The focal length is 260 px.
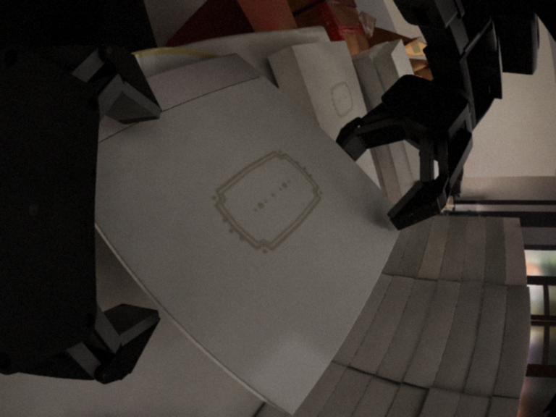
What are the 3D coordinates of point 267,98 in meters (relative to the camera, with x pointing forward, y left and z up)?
(0.215, 0.009, 0.097)

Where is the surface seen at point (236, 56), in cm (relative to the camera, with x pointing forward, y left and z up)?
(22.9, 4.2, 15.4)

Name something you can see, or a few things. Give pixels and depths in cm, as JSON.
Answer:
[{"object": "white box", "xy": [233, 255], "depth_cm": 13.9}, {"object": "stacked box", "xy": [402, 350], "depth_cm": 31.0}]

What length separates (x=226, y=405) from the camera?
27.1cm

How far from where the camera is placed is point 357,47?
1273 millimetres

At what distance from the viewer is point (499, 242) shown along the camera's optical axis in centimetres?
37.8

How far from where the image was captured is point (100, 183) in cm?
12.2

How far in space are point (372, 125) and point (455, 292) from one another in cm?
31.8

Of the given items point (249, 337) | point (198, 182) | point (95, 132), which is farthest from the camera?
point (198, 182)

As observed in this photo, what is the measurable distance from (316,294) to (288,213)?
54 millimetres

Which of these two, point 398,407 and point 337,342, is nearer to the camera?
point 337,342

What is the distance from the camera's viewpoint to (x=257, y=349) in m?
0.120

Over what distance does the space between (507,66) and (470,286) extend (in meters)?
0.335

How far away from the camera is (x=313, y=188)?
0.188 metres

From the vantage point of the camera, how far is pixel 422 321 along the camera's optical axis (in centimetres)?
33.3

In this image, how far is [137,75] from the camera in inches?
4.05

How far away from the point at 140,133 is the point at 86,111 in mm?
93

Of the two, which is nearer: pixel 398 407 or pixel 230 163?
pixel 230 163
